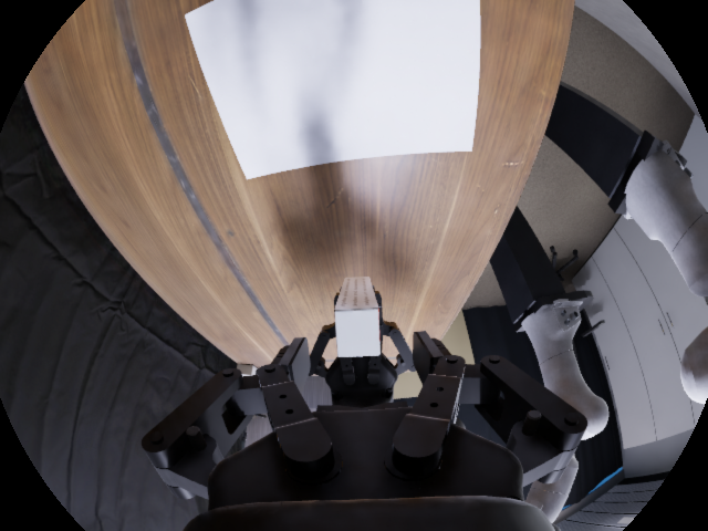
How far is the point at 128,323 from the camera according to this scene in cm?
48.0

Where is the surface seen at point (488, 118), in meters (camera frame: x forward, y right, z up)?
(0.237, 0.153, 0.167)

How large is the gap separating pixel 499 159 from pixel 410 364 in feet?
0.902

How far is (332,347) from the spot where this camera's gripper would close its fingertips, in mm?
636

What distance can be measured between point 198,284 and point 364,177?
40.6cm

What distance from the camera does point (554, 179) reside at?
48.45 inches

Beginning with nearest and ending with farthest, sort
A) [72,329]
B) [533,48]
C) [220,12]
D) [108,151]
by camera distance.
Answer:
[220,12], [533,48], [108,151], [72,329]

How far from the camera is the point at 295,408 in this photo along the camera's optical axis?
69 millimetres

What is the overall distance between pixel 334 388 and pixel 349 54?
352mm

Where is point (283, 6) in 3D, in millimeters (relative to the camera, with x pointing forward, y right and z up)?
(143, -63, 231)

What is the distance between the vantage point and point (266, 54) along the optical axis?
18.1cm

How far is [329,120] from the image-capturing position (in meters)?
0.244

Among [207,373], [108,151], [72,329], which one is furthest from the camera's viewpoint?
[207,373]

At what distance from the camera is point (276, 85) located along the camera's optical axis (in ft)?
0.683

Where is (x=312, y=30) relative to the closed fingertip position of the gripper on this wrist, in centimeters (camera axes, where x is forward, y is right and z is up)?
(2.0, -4.2, 26.4)

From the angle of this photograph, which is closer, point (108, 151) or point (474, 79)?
point (474, 79)

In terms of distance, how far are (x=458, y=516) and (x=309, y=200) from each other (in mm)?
340

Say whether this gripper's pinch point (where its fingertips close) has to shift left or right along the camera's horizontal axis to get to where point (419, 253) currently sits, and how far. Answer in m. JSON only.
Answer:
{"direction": "right", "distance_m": 0.105}

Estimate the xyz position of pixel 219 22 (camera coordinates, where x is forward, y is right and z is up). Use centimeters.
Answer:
(14.4, -12.6, 22.8)

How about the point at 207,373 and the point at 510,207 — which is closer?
the point at 510,207

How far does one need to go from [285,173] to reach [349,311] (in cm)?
20.9

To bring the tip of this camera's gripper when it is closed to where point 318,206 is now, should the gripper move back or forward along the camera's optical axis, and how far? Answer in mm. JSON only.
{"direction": "forward", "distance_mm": 192}

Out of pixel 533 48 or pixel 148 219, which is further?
pixel 148 219

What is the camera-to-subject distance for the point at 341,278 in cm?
46.9

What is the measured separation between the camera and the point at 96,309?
383 millimetres

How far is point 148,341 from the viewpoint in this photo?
0.548 meters

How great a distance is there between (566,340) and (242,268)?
0.805 meters
